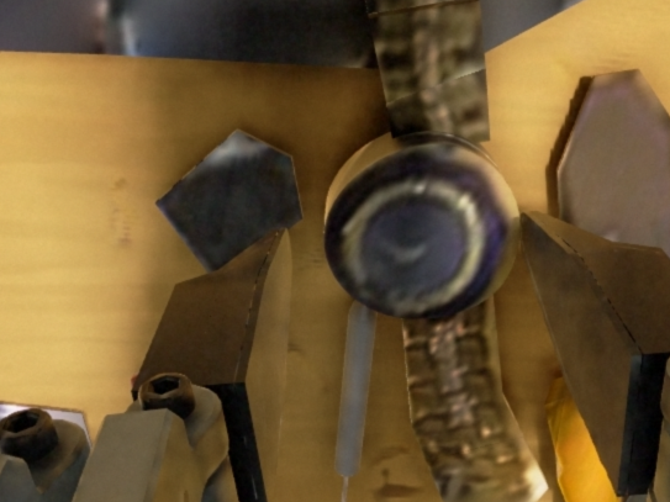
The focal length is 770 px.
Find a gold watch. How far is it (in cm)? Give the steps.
Position in the image: (406, 258)
Edges: (324, 250), (520, 229)
Span in the image = √((520 - 324)² + (250 - 229)²) = 197 px
Physical span ≈ 3.5 cm
Distance = focal length · physical span / span in the image = 770 · 3.5 / 197 = 13.7 cm
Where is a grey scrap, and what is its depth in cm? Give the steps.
Position in the image: (225, 206)
Edges: (182, 240), (292, 156)
Span in the image = √((292 - 182)² + (240 - 156)²) = 138 px
Physical span ≈ 2.7 cm
Distance = focal length · physical span / span in the image = 770 · 2.7 / 138 = 15.1 cm
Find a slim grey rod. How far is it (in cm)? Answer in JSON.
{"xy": [352, 385], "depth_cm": 16.2}
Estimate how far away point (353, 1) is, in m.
0.128
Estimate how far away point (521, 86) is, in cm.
13.9
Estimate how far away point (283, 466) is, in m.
0.180
